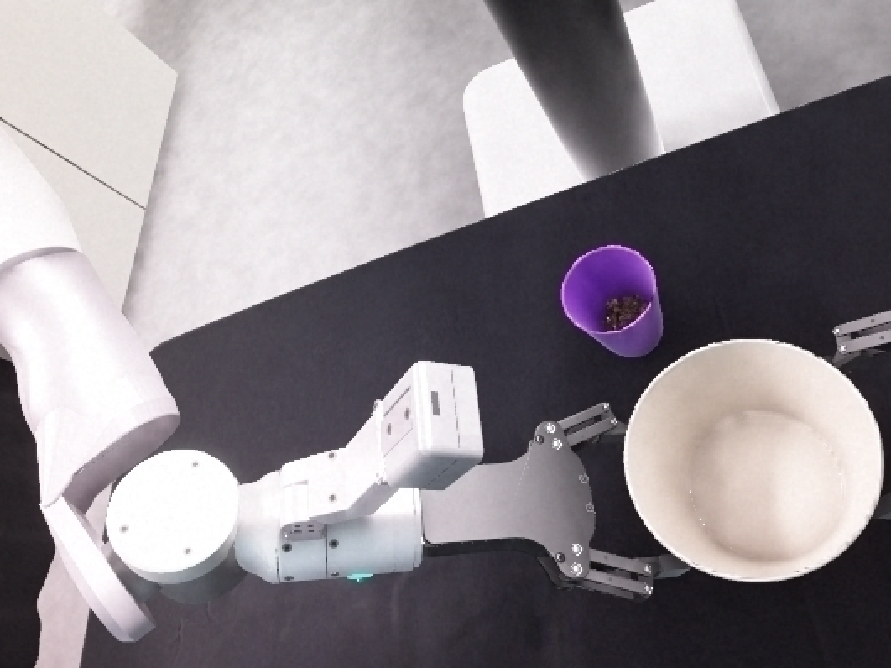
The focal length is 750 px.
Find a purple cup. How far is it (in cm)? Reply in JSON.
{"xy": [584, 294], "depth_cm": 53.5}
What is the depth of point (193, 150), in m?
2.04
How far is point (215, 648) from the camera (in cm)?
60.1
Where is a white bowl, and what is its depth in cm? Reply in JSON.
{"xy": [729, 499], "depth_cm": 45.1}
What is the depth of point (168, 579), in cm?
35.1
